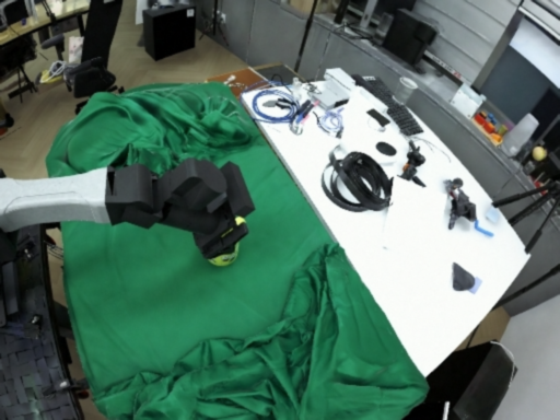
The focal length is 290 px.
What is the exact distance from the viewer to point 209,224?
46.6 cm

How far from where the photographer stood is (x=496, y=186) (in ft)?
4.38

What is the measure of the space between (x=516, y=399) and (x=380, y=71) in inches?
78.23

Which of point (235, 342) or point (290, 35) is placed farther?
point (290, 35)

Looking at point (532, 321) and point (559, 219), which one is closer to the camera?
point (559, 219)

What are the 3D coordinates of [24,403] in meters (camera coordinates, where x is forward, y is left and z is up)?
(0.371, 0.579, -0.437)

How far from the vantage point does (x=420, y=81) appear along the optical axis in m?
1.42

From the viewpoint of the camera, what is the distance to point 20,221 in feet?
0.96

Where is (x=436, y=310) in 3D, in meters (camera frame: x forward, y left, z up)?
(0.740, -0.463, -0.295)

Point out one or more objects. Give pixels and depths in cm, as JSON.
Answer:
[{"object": "black coiled band", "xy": [365, 168], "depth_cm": 97.5}, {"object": "blue cable", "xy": [268, 117], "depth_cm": 105.1}]

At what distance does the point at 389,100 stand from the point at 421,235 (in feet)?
2.44

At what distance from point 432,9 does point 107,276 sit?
6.990 ft

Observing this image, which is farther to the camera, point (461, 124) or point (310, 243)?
point (461, 124)

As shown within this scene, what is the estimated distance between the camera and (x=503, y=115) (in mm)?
1410

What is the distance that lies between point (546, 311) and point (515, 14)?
1.75m

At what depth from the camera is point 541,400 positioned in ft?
2.29

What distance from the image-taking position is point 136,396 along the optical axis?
460 mm

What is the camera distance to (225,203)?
0.49 meters
